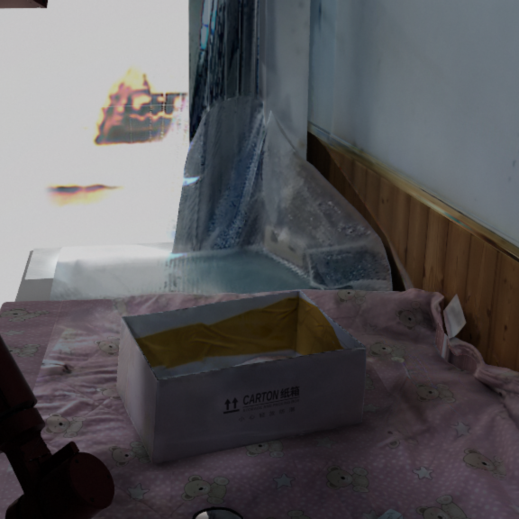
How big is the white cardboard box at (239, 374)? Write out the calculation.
Actual size ≈ 37.7 cm
Edges: (118, 393), (365, 355)
Size in the image = √((365 - 118)² + (393 - 355)²) = 250 px
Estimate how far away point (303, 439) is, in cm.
110.9
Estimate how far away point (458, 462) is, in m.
1.03
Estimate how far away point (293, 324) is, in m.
1.32
